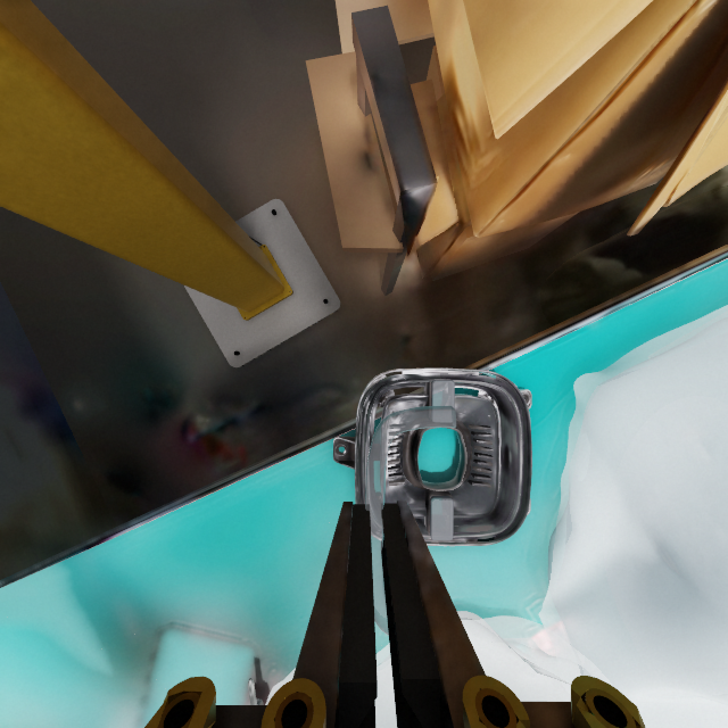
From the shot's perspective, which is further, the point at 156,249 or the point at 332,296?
the point at 332,296

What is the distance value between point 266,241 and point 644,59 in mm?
911

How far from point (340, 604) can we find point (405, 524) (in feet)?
0.13

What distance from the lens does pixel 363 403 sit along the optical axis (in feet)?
0.60

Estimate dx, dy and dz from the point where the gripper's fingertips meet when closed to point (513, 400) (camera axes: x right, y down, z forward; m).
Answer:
(0.097, -0.048, 0.063)

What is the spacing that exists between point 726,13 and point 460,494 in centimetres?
44.9

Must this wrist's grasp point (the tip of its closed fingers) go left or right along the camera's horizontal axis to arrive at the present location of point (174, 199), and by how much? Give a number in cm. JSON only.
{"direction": "left", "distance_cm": 28.6}

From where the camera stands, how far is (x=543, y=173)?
13.79 inches

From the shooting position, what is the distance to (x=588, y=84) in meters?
0.28

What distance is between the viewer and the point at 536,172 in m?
0.36

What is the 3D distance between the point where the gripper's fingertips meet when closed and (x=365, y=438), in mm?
66

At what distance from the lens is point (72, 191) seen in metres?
0.31

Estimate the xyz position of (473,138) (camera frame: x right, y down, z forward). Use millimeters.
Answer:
(195, -400, 467)

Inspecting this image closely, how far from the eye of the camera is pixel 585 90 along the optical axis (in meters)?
0.28

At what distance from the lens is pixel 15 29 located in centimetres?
21.6

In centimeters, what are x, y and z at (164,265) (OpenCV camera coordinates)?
(-37.8, -18.6, 49.9)

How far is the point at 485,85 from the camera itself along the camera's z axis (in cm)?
29.8

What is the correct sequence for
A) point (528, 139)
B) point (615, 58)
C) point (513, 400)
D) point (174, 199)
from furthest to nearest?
point (174, 199) > point (528, 139) > point (615, 58) > point (513, 400)

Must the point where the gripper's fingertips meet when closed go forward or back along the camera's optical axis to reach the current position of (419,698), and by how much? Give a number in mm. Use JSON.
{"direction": "back", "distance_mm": 65}

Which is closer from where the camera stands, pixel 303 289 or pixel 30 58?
pixel 30 58

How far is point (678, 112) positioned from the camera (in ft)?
1.08

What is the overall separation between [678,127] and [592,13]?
293mm

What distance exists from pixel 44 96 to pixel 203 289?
417 mm

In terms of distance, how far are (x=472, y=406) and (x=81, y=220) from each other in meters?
0.53

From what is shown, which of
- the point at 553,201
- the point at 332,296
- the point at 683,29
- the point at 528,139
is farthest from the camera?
the point at 332,296

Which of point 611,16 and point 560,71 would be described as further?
point 560,71

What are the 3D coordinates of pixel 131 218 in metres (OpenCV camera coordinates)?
(-0.338, -0.210, 0.382)
